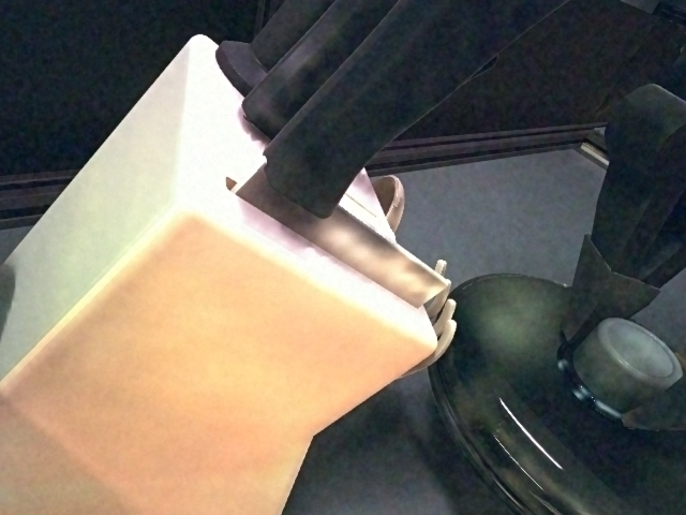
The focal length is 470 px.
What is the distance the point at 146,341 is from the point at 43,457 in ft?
0.156

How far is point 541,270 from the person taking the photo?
1.096 feet

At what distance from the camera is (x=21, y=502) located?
4.54 inches

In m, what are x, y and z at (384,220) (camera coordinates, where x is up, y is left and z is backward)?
(0.010, -0.012, -0.131)

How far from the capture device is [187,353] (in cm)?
8.8

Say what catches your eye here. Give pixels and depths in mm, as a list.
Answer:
- dark utensil handle (396, 71): 62 mm

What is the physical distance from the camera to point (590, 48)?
47.2cm

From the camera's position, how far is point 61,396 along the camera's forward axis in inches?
3.55

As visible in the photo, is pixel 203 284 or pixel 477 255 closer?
pixel 203 284

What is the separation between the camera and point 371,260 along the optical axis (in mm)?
92

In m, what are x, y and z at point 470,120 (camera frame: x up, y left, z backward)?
(0.130, -0.120, -0.445)

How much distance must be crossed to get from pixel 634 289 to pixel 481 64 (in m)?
0.116

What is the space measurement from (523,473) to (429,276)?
0.066 metres

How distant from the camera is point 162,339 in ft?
0.277

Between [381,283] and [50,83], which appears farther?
[50,83]

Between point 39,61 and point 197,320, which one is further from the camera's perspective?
point 39,61

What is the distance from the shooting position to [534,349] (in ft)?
0.510

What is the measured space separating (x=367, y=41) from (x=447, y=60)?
0.012m
